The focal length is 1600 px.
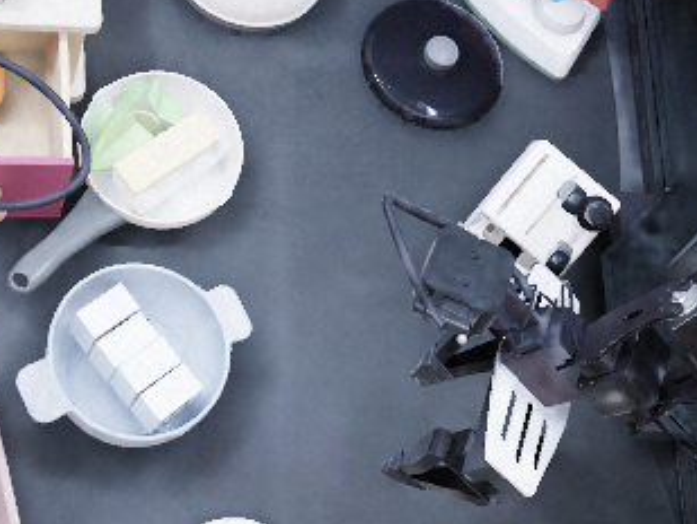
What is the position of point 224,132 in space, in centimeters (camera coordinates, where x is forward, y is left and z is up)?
(113.8, 8.9, 9.3)

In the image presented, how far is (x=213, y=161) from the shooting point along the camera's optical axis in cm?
112.6

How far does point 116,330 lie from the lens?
102.6cm

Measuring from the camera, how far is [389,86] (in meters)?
1.199

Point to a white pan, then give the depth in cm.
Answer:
[46,258], 104.8 cm

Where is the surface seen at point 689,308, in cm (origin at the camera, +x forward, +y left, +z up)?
(86.2, -18.2, -2.5)

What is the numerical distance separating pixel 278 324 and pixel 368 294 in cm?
7.2

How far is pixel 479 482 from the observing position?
37.07 inches

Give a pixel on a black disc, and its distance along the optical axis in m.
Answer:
[402, 57], 1.209 m

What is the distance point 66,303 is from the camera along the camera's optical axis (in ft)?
3.361

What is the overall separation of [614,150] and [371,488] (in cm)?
34.5

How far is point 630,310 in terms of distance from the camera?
35.11 inches

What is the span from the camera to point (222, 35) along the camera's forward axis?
1190 mm

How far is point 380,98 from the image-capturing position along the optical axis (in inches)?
47.31

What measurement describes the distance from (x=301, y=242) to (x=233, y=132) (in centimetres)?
9.3

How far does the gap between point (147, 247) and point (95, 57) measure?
0.151 metres
